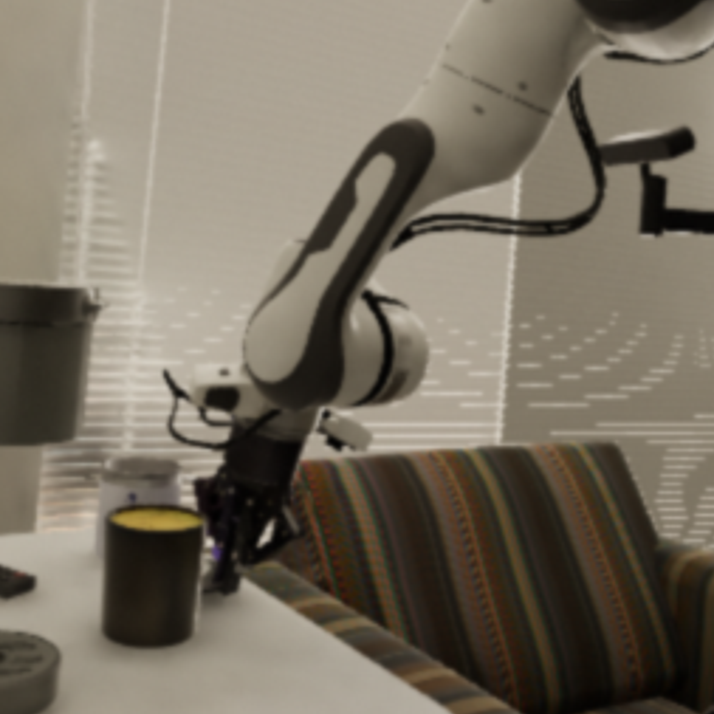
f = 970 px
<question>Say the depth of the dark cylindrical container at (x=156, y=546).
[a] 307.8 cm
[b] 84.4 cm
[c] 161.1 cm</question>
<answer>b</answer>
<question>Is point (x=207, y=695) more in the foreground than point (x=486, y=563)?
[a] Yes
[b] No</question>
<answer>a</answer>
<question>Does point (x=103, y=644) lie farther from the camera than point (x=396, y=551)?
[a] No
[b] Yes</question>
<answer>a</answer>
